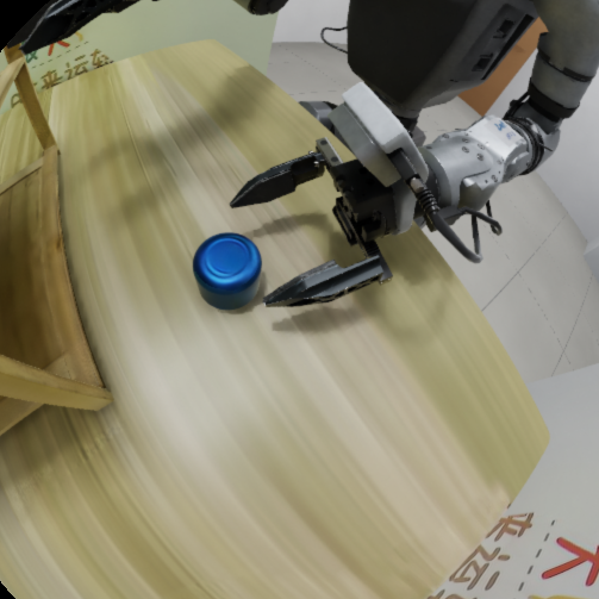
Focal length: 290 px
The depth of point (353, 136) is 124 millimeters.
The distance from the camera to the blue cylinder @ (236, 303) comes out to 216 millimeters.
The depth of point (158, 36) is 418 millimeters.
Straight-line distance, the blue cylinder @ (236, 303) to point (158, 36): 698 millimeters.
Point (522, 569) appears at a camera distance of 114 millimeters.
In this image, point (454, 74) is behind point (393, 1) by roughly 42 millimeters.
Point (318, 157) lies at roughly 200 millimeters from the camera.
